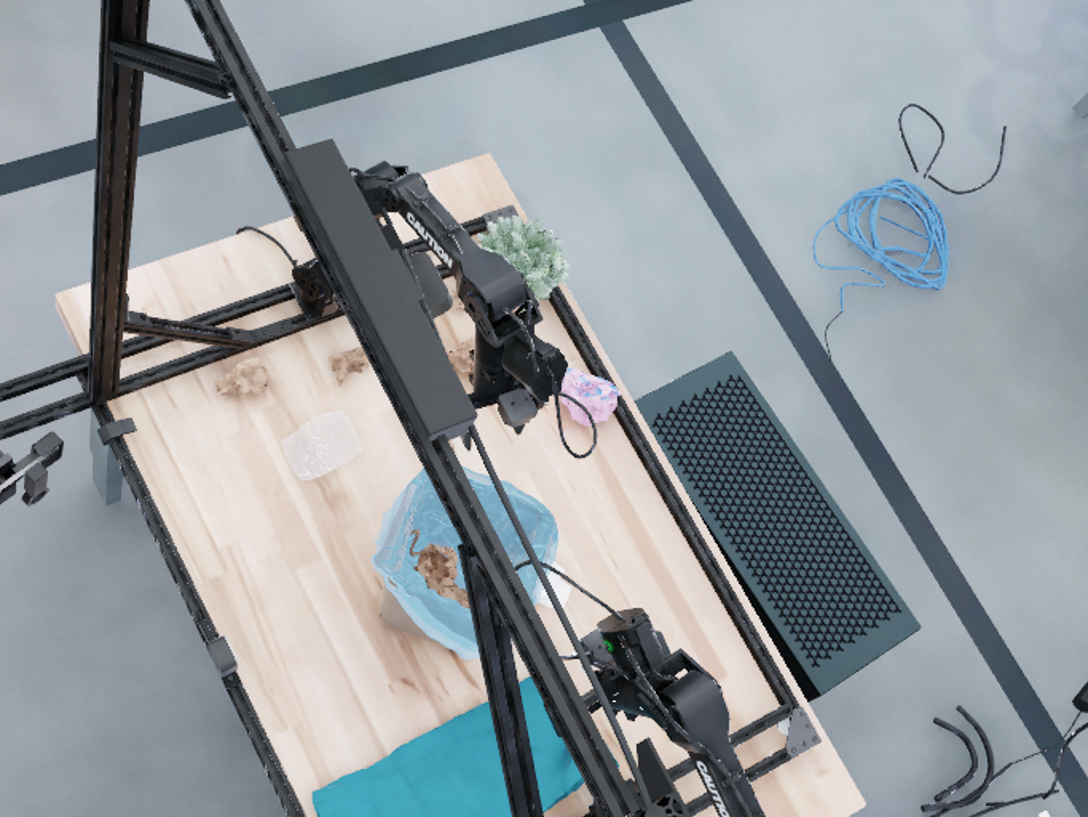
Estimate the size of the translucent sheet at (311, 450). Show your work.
Real size ≈ 11.5 cm
Edges: (289, 464), (353, 426)
Size in pixels = √((353 - 289)² + (464 - 426)²) = 74 px
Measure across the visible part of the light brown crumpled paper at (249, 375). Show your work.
Real size ≈ 6.7 cm
Edges: (221, 377), (267, 375)
Size in pixels = √((267 - 221)² + (377 - 375)²) = 46 px
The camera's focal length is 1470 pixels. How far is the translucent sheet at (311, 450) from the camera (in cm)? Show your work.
Distance from the camera = focal length × real size / size in pixels = 1470 × 11.5 / 74 = 228.4 cm
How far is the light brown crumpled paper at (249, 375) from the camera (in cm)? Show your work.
Distance from the camera = focal length × real size / size in pixels = 1470 × 6.7 / 46 = 214.1 cm
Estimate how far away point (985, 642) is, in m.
3.27
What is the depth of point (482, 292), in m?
1.79
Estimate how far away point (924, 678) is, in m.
3.19
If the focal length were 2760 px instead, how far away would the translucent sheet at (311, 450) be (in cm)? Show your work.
Distance from the camera = focal length × real size / size in pixels = 2760 × 11.5 / 74 = 428.9 cm
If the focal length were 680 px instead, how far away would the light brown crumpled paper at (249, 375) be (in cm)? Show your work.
Distance from the camera = focal length × real size / size in pixels = 680 × 6.7 / 46 = 99.0 cm
